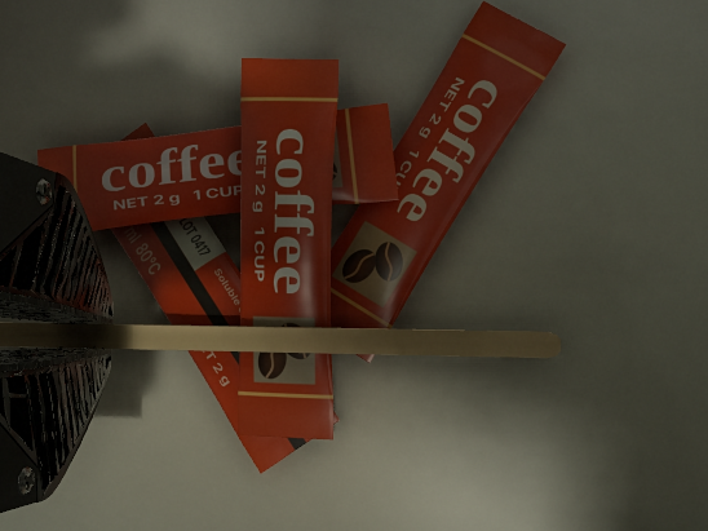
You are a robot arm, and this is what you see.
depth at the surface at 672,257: 202mm
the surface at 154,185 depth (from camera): 210mm
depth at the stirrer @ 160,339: 188mm
